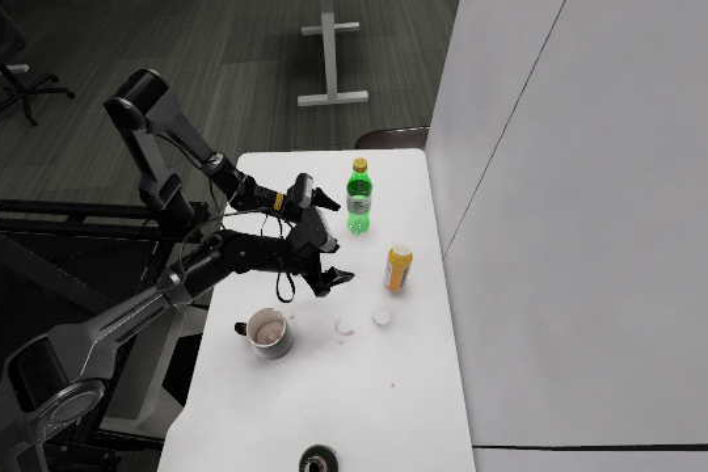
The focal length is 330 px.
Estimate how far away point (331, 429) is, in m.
0.66
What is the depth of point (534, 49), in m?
0.42
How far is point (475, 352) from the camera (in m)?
0.62
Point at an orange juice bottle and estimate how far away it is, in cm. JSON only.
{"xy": [393, 281], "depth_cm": 75.3}
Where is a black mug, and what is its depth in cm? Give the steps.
Pixel: (278, 342)
Edges: (251, 315), (288, 352)
Size in the image = √((288 − 251)² + (352 − 315)²) = 52 px
Physical size ≈ 11.3 cm
Distance from the camera = focal length × physical size / size in the image = 330 × 11.3 / 52 = 71.7 cm
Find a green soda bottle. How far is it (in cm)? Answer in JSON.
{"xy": [362, 199], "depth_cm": 76.4}
